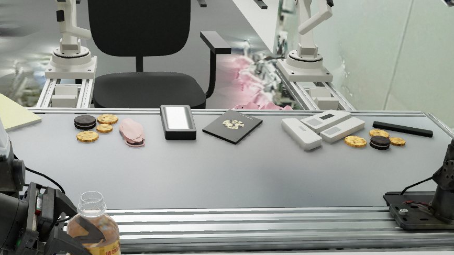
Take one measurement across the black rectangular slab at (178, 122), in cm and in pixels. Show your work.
Real span ≈ 7.7 cm
Opposite edges: (161, 122), (194, 122)
Span in the image = 194 - 161 = 33 px
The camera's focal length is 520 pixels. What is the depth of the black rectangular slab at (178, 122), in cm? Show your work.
Depth = focal length · real span / span in the image = 520 · 7.7 / 33 = 121.3 cm
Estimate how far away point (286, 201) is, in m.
1.00
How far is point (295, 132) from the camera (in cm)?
122.7
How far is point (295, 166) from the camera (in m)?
1.13
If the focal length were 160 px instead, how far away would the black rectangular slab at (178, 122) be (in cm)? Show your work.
Depth = focal length · real span / span in the image = 160 · 7.7 / 33 = 37.3 cm
